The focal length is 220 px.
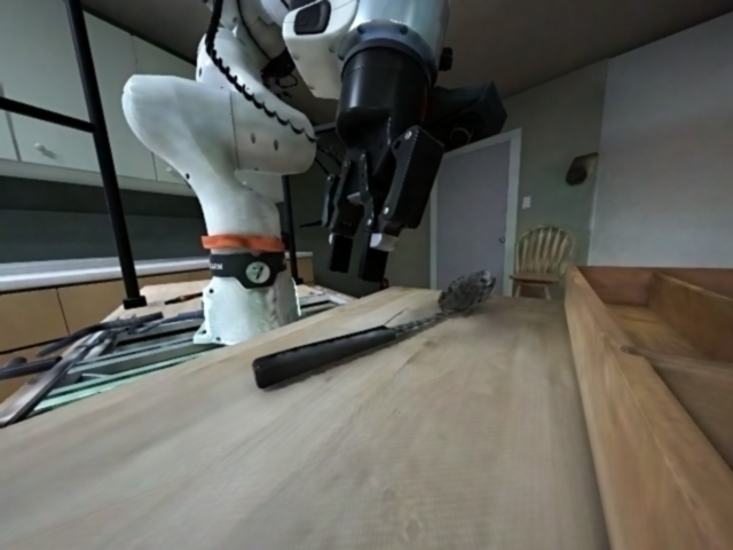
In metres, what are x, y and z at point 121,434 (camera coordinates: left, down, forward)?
(0.129, 0.084, 0.115)

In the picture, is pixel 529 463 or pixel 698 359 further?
pixel 529 463

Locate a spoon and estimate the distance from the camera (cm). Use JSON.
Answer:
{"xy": [276, 364], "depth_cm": 14.7}

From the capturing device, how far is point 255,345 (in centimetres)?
21.4

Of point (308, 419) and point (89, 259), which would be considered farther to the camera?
point (89, 259)

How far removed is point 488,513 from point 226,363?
0.629ft

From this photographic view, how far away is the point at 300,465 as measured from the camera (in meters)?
0.094

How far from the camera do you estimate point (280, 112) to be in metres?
0.337

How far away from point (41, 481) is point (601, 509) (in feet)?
0.717

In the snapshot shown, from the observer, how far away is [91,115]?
2.003ft

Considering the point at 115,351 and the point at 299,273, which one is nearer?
the point at 115,351

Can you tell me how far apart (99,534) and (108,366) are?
1.109 feet

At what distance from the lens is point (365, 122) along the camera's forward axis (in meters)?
0.170

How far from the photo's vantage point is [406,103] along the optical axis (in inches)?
6.41

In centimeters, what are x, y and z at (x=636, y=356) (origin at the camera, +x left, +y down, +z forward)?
(-8.8, 2.7, 7.1)

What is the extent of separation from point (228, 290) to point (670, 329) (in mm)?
494

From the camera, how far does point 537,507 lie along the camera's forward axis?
7.5cm

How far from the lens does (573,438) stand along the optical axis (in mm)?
100
